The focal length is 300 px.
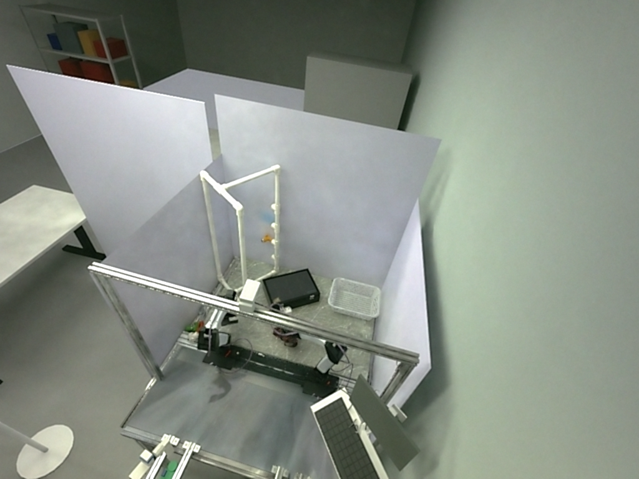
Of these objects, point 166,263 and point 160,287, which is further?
point 166,263

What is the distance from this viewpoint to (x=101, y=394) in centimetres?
227.4

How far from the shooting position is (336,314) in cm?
212.5

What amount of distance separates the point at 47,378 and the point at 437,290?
2.885m

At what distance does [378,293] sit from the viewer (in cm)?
218.9

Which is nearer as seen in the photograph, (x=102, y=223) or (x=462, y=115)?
(x=462, y=115)

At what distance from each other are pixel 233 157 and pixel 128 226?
1269 mm

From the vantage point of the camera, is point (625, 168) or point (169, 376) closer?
point (625, 168)

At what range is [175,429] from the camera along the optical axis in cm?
153.1

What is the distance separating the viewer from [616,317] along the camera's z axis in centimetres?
48.7

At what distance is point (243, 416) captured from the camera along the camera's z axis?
1.603 meters

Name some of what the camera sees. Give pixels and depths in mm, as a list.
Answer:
- black box [301,282]: 2184 mm
- white plastic basket [336,286]: 2245 mm

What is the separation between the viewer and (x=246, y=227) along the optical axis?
2.213 metres

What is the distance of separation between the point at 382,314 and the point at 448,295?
2.855 feet

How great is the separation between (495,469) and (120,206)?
2.665 metres

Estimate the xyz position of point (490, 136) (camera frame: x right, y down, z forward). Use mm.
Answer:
(631, -378, 1121)

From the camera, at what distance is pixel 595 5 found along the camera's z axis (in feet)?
2.289

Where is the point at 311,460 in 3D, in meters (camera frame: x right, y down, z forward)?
(-0.038, 1.086, 1.495)
